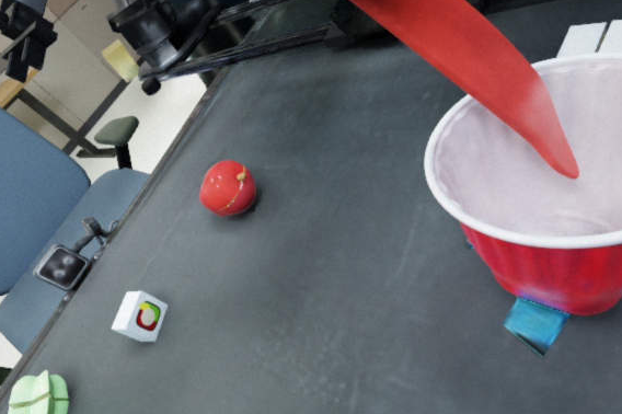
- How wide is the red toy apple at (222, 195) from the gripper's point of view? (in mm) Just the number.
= 39
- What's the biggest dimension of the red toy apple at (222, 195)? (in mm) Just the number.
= 56
